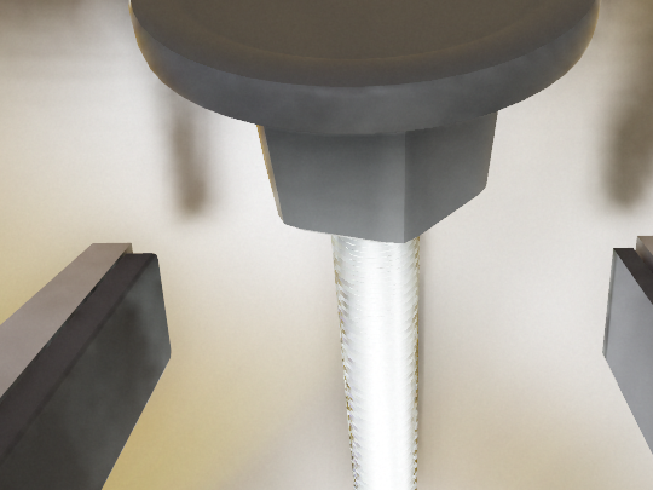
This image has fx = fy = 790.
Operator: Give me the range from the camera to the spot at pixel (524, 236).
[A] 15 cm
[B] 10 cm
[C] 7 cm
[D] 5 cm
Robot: [B]
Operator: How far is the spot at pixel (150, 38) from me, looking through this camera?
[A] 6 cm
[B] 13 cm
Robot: [A]
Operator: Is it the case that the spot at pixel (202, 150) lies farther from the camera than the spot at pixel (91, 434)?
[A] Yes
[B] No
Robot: [A]
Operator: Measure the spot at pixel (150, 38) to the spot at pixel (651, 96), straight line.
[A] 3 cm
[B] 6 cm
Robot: [B]
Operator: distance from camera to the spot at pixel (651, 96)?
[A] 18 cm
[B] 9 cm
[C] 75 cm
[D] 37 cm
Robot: [B]
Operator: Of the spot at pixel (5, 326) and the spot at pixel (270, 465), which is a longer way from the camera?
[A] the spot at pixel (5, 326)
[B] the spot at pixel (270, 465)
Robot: [B]
